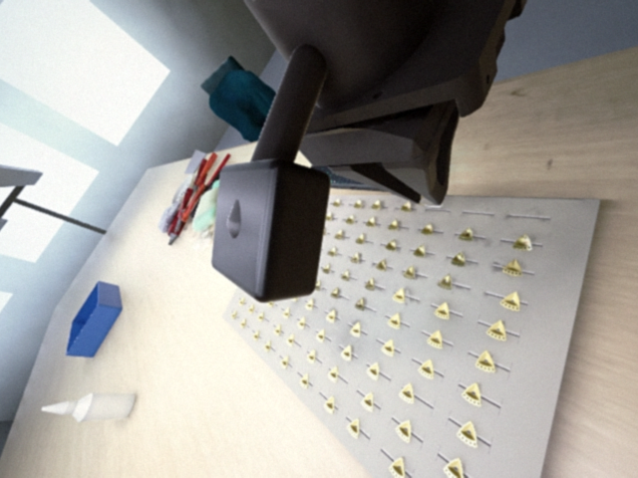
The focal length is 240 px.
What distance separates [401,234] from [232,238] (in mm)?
157

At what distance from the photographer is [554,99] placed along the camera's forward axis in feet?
0.595

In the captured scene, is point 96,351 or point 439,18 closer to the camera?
point 439,18

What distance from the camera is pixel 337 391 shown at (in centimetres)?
17.7

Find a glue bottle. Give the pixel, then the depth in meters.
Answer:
(96,410), 0.358 meters

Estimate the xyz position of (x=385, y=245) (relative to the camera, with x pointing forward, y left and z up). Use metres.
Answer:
(0.207, -0.058, -0.006)

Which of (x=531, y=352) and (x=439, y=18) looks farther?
(x=531, y=352)

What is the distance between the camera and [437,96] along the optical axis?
0.071 meters

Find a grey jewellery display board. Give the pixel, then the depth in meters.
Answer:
[540, 355], 0.119 meters

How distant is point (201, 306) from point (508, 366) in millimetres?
400

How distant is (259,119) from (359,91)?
103.5cm

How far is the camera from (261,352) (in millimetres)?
245

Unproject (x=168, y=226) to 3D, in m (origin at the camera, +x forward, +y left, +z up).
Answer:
(0.701, 0.433, 0.036)

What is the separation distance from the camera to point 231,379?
0.902 ft

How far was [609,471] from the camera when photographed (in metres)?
0.101

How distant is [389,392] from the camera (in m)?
0.155

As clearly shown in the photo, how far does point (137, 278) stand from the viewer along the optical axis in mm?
718

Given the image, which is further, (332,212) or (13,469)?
(13,469)

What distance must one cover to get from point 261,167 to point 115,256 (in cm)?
140.0

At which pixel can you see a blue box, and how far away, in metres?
[92, 317], 0.630 metres
